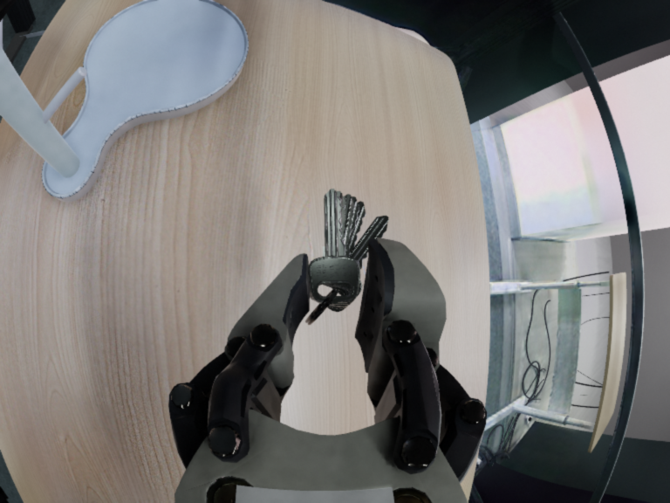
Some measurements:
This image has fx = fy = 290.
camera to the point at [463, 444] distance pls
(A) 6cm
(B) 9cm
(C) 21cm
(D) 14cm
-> (A)
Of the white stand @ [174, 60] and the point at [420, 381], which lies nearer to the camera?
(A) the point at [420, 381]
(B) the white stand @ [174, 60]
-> (A)
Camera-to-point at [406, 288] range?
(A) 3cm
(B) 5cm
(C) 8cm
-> (C)
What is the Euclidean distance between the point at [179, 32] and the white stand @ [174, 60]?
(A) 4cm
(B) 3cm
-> (A)
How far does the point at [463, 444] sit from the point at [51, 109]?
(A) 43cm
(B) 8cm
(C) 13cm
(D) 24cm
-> (D)
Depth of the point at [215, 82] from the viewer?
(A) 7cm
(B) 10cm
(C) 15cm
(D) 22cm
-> (D)
